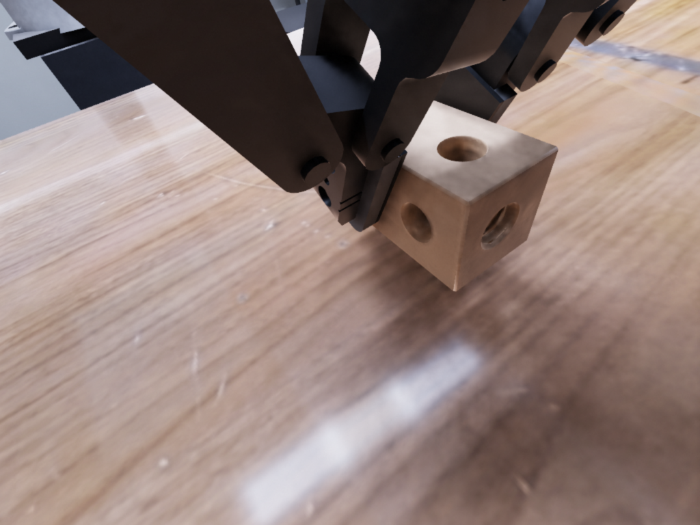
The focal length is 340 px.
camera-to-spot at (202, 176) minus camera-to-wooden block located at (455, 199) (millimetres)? Around 119 millimeters, I think.
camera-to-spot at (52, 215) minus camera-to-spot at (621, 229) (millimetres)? Around 57 millimeters, I think.
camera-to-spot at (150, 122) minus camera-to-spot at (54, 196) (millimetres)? Around 47 millimeters, I think.
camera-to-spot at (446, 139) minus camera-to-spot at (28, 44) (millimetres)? Around -318 millimeters, I think.
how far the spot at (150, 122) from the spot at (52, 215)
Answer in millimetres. Around 97 millimeters.
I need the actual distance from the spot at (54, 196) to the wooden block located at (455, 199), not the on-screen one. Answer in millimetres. Somewhere around 233 millimeters.
